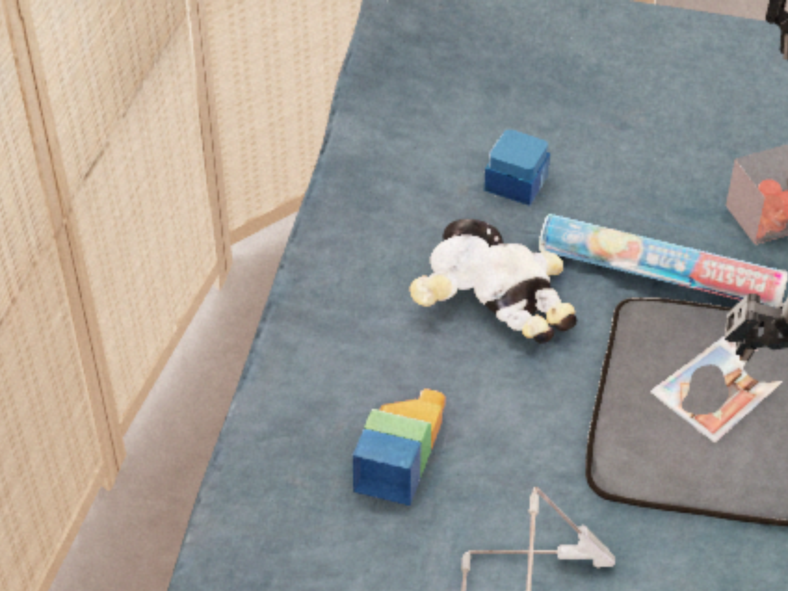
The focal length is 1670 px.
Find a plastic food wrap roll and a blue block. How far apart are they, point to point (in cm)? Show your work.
Plastic food wrap roll: pixel (629, 248), depth ≈ 196.3 cm
Blue block: pixel (526, 175), depth ≈ 203.4 cm
Gap in the image plane ≈ 15.1 cm
Depth gap = 203.4 − 196.3 = 7.1 cm
Straight-line distance = √(gap in the image plane² + depth gap²) = √(15.1² + 7.1²) = 16.7 cm
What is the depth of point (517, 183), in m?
2.046
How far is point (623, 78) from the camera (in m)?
2.241
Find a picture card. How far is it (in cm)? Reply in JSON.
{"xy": [722, 354], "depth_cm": 190.5}
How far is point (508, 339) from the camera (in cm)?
191.3
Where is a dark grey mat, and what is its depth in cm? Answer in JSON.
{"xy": [656, 461], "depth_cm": 179.5}
